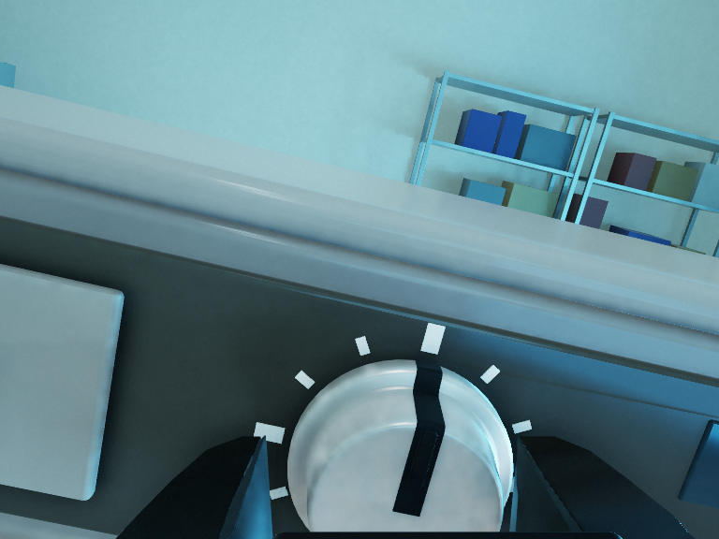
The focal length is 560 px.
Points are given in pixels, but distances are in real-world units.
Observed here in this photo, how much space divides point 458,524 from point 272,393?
0.155 ft

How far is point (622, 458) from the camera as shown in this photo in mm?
129

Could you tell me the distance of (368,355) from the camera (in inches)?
4.86

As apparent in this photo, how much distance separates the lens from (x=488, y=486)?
0.109 metres

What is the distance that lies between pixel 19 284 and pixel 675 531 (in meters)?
0.125

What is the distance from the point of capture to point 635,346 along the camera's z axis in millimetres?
127

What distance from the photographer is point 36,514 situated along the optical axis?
0.132m

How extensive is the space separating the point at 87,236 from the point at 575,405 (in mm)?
113

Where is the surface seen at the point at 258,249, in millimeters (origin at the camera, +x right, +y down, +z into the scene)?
(-22, -4, 121)

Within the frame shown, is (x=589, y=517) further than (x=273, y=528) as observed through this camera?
No

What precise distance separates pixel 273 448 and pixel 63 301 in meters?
0.055

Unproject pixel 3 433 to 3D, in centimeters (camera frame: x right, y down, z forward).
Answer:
(-7.7, 3.6, 12.2)

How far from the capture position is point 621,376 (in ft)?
0.410

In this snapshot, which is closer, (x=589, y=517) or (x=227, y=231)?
(x=589, y=517)

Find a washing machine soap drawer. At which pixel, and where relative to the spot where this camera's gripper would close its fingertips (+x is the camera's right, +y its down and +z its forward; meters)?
(39,400), offset (-0.075, -0.017, 0.004)

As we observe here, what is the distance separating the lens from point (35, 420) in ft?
0.398

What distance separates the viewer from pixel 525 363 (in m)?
0.124
